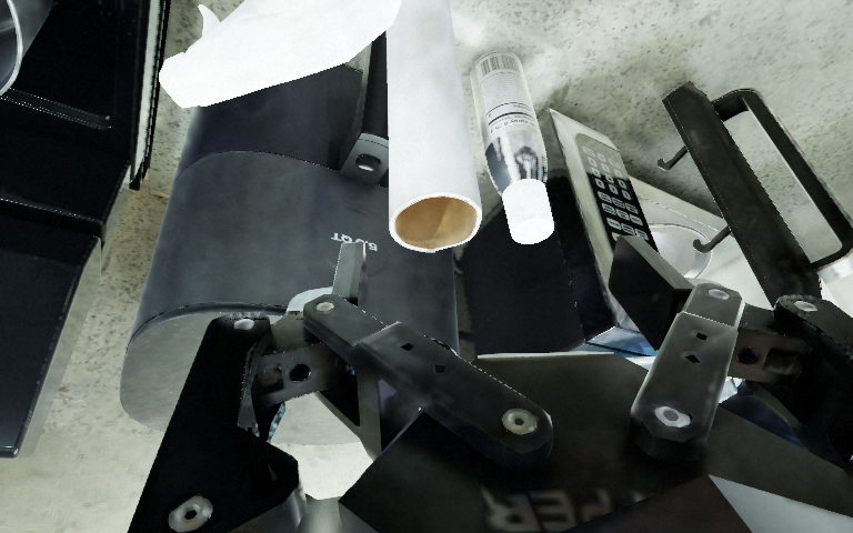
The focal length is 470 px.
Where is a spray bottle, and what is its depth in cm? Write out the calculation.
Location: (505, 113)
Opposite edges: (478, 128), (535, 113)
Size in pixels = √((535 − 478)² + (128 − 113)²) = 59 px
True size ≈ 5.2 cm
Depth = focal length × true size / size in pixels = 470 × 5.2 / 59 = 41.4 cm
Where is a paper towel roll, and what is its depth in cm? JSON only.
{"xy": [440, 174], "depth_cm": 22.7}
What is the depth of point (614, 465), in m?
0.076
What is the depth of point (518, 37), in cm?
45.2
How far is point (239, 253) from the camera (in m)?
0.305
